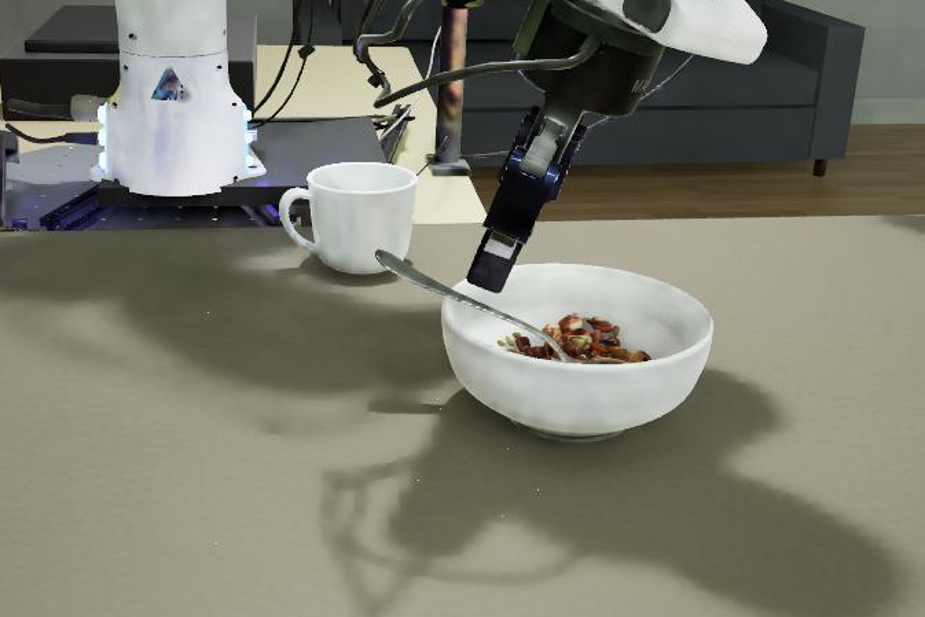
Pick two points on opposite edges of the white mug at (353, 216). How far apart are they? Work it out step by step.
Actual size ≈ 10.8 cm
Opposite edges: (279, 208), (412, 223)
Apparent size = √((412 − 279)² + (223 − 208)²) = 134 px
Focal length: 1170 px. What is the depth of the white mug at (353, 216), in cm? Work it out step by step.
Distance = focal length × actual size / apparent size = 1170 × 10.8 / 134 = 94.3 cm
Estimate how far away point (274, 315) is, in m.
0.876
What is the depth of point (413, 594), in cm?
55.9
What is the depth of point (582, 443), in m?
0.701
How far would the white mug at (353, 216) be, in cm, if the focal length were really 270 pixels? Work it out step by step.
Distance = focal length × actual size / apparent size = 270 × 10.8 / 134 = 21.8 cm
